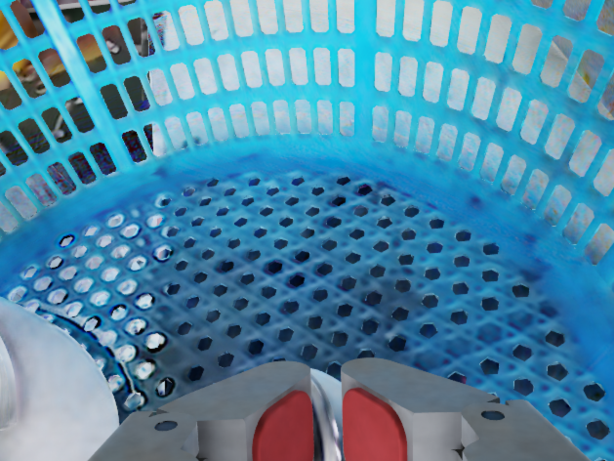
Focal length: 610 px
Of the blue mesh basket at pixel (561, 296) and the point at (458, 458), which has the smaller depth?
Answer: The point at (458, 458) is nearer the lens.
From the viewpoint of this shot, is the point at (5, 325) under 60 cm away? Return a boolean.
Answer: true
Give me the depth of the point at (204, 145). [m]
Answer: About 0.40 m.
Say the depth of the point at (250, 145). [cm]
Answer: 39 cm, roughly.
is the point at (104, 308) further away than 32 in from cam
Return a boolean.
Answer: false
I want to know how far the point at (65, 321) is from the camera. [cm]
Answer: Roughly 34 cm from the viewpoint.
